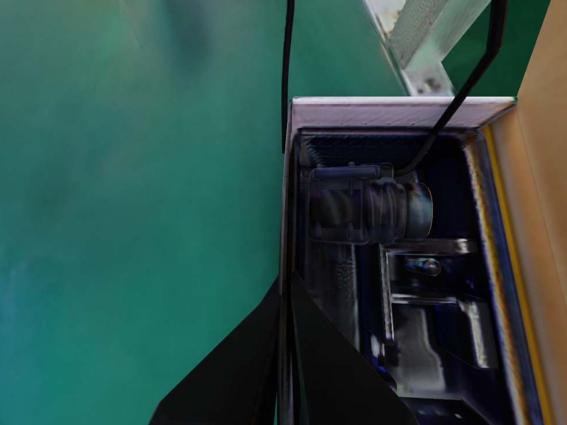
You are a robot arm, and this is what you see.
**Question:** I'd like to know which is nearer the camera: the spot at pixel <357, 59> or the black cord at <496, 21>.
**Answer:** The black cord at <496, 21>

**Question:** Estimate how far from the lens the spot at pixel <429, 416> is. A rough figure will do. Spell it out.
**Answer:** Ten centimetres

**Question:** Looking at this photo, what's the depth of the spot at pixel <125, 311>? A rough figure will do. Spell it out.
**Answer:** Sixteen centimetres

